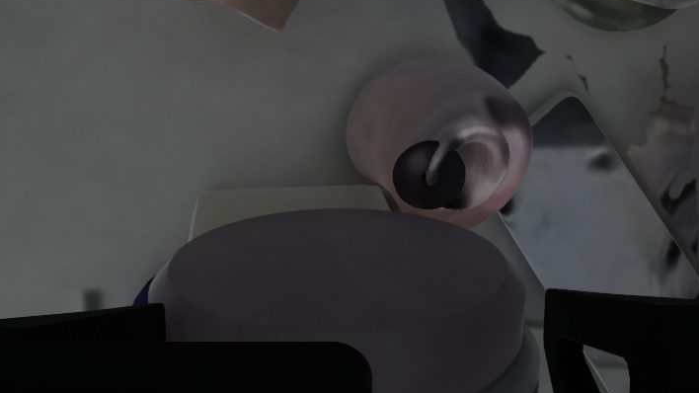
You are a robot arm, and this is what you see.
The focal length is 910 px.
What is point x=485, y=129's position relative to the fingertips, in the tool frame? -> 4.2cm right; 2.4cm up; 9.6cm forward
Looking at the image, is point x=323, y=190 situated on the gripper's left or right? -> left
Along the line the hand is pointing, how far ahead of the fingertips does point x=323, y=190 lie? -> around 20.1cm
Give the along-axis distance from the fingertip plane to point x=220, y=248. -> around 3.5cm
what in-plane offset gets the end effector aligned with point x=220, y=248 in the wrist cam view -> 3.7cm left; 0.5cm up
